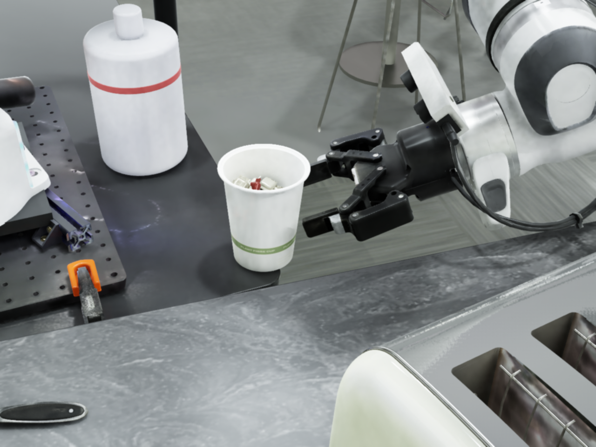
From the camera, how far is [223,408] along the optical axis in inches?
22.91

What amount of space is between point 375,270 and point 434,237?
1676 millimetres

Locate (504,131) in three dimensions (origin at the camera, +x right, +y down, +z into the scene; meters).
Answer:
(0.196, -0.088, 0.766)

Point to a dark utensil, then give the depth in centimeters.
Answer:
(65, 411), 57.0 centimeters

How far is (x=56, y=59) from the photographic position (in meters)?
1.231

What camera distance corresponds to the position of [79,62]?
4.022 feet

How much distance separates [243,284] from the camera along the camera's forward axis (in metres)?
0.820

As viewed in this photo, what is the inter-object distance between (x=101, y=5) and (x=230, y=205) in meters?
0.758

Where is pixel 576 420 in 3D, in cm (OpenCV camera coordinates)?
(12.4, 8.8, 36.1)

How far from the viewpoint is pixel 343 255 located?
227.6cm

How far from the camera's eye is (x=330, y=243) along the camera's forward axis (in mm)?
2319

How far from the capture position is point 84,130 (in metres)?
1.063

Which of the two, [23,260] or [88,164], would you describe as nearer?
[23,260]

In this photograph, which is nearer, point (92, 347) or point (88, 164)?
point (92, 347)

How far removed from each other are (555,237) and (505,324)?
37.2cm

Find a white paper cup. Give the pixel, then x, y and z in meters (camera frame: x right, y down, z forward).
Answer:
(272,193), at (-0.024, -0.029, 0.763)

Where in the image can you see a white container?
[125,62]

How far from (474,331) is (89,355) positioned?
333 mm

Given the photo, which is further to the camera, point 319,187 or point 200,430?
point 319,187

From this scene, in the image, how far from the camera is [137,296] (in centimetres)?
80.3
